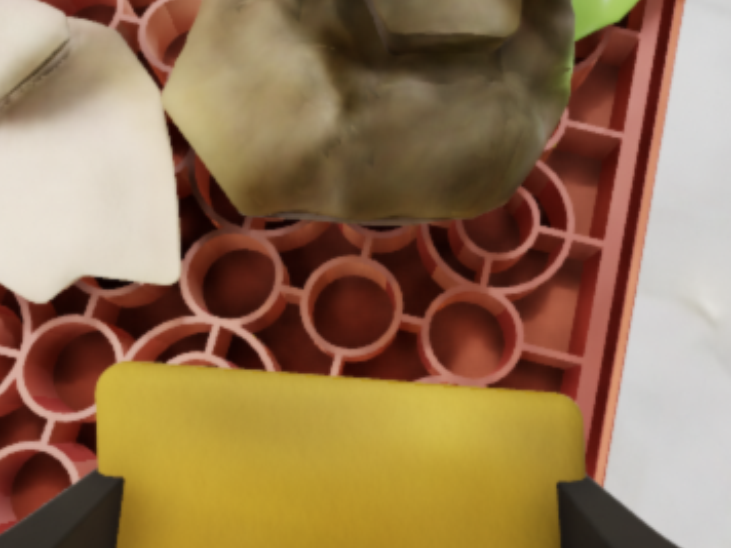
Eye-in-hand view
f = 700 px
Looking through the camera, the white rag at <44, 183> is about 190 mm away.
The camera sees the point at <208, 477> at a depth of 93 mm.
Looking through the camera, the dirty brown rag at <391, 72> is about 170 mm away.
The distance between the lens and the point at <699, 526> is 795 mm.
